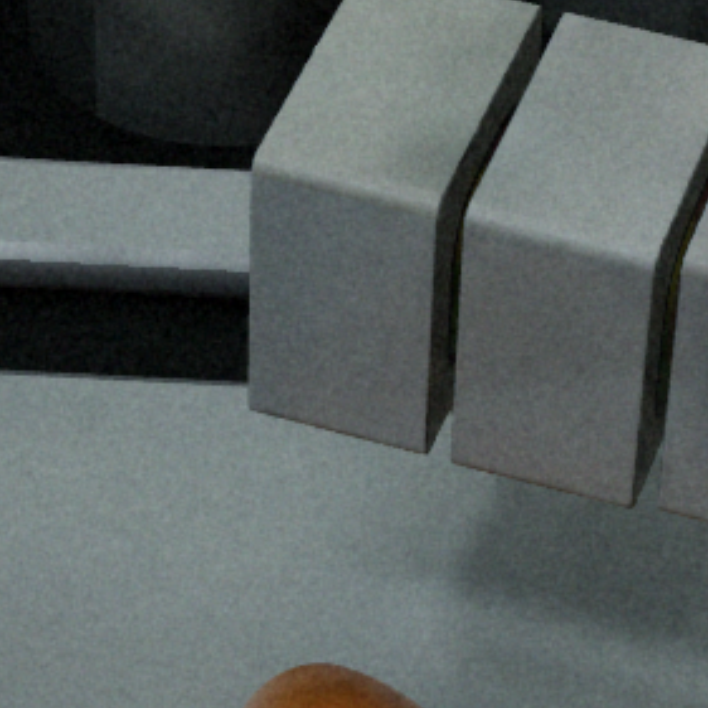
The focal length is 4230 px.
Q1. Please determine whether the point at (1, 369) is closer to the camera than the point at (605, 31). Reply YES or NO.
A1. NO

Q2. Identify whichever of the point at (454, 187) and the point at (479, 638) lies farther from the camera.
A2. the point at (479, 638)

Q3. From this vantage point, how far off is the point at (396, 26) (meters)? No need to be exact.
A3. about 0.45 metres

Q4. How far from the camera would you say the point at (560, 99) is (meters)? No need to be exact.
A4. about 0.45 metres

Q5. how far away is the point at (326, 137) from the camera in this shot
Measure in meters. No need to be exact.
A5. about 0.44 metres

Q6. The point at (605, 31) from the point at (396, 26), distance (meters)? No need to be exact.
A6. about 0.02 metres

